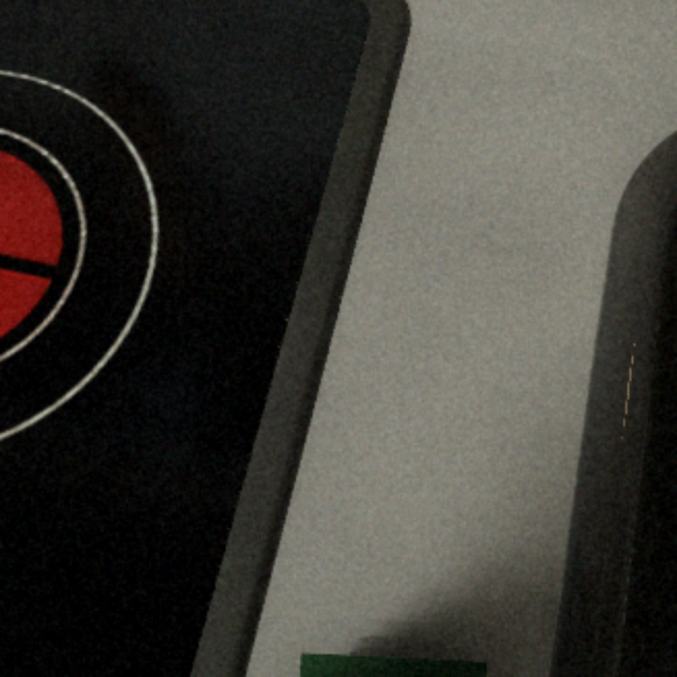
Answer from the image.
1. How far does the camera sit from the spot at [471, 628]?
About 0.173 m.
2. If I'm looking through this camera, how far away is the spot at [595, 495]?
About 0.176 m.
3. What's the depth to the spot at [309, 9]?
About 0.224 m.
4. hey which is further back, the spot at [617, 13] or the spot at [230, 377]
The spot at [617, 13].
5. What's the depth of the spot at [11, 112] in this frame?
About 0.215 m.
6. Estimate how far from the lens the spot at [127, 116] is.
About 0.213 m.
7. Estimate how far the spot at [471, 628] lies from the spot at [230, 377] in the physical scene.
About 0.065 m.
